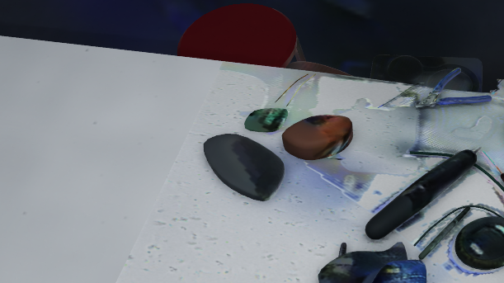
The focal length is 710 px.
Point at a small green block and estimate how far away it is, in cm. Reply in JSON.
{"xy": [262, 120], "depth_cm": 116.2}
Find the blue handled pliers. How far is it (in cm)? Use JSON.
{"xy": [432, 96], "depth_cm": 113.0}
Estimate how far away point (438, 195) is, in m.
1.00
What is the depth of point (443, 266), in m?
0.94
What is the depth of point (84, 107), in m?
1.26
